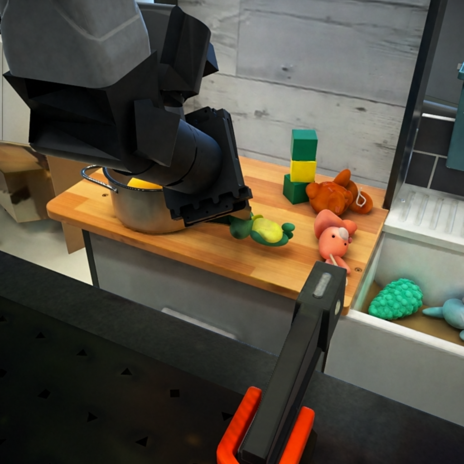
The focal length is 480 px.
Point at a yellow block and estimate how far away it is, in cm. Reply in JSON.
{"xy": [306, 167], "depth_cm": 59.3}
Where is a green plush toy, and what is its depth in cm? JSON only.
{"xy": [273, 234], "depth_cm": 49.8}
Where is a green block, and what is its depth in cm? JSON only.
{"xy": [302, 148], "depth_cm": 58.0}
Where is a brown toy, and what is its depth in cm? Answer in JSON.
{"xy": [332, 200], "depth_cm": 57.0}
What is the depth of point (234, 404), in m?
0.208
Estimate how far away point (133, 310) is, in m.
0.270
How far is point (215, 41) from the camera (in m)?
0.658
